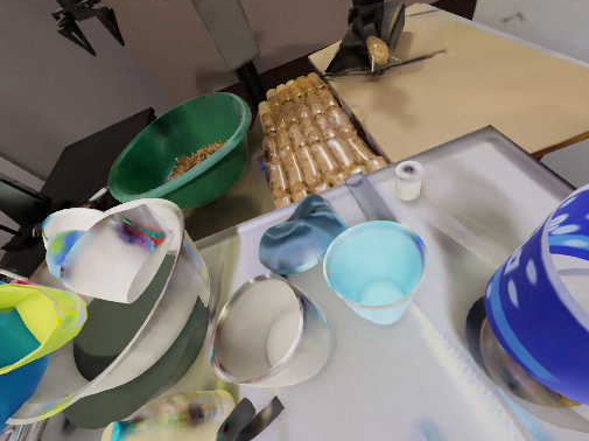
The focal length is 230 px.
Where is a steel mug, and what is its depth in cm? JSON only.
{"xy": [263, 342], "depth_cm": 28.5}
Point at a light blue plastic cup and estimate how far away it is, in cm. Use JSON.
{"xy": [379, 288], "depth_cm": 29.4}
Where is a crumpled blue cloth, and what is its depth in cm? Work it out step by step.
Position in the image: (311, 230)
Edges: (267, 269), (333, 211)
Size in the image = √((333 - 267)² + (269 - 211)²) = 88 px
Physical size ≈ 12.6 cm
Depth = focal length · physical size / size in the image = 230 · 12.6 / 88 = 32.9 cm
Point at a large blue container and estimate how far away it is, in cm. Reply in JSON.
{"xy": [587, 357], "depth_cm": 9.1}
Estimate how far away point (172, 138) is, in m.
0.925
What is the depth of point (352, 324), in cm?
28.3
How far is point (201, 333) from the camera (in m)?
0.314
